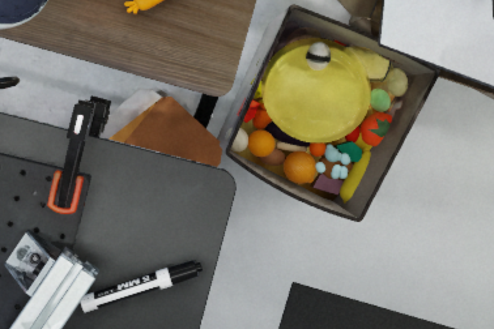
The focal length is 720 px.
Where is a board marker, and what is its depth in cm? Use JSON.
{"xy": [165, 277], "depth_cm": 69.2}
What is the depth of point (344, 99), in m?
1.242
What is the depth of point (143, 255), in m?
0.708
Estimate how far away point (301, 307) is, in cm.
143.7
